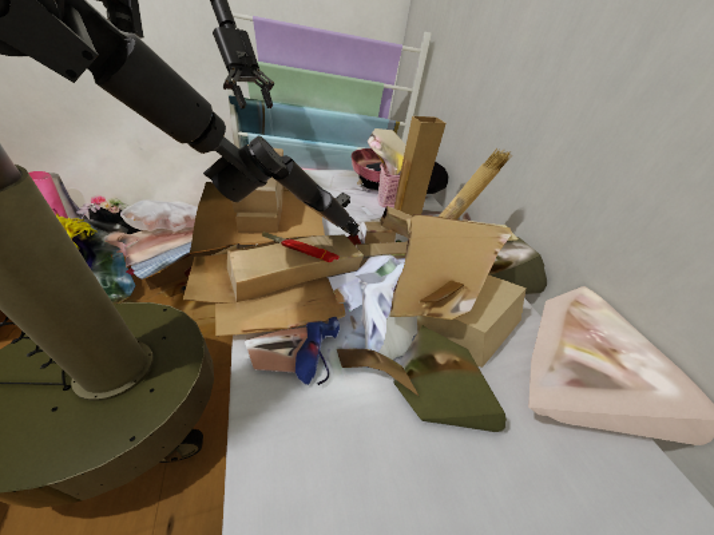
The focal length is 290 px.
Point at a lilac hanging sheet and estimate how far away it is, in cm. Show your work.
Location: (338, 59)
Edge pixels: (255, 38), (398, 66)
Size in the image = √((398 − 255)² + (66 − 38)²) = 146 px
Actual size ≈ 58.0 cm
Depth = focal length × actual size ÷ size in the image = 290 × 58.0 ÷ 146 = 115.2 cm
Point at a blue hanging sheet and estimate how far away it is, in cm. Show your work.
Location: (354, 129)
Edge pixels: (322, 141), (326, 109)
Size in the image = √((326 − 322)² + (141 − 109)²) = 32 px
Actual size ≈ 14.2 cm
Depth = focal length × actual size ÷ size in the image = 290 × 14.2 ÷ 32 = 128.7 cm
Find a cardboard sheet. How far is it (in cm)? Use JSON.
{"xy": [459, 254], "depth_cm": 59.8}
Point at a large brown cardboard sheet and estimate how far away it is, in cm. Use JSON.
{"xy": [294, 301], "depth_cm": 59.7}
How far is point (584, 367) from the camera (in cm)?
50.9
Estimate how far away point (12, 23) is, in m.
0.176
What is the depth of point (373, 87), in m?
1.250
